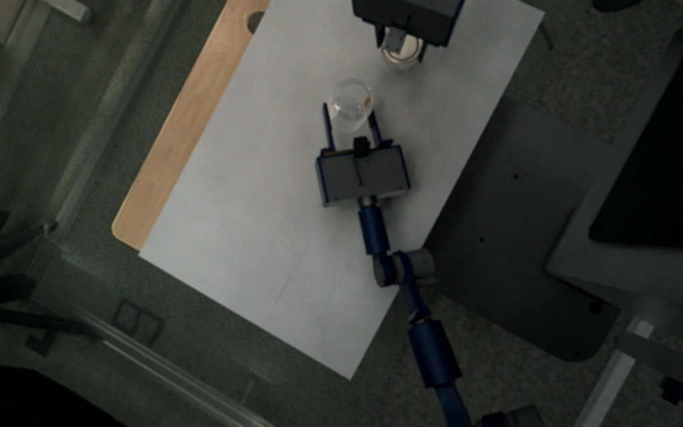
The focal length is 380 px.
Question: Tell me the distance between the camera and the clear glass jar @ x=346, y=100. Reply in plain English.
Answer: It's about 29.0 inches away.

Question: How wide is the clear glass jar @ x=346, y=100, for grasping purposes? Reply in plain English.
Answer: 3.2 inches or so.

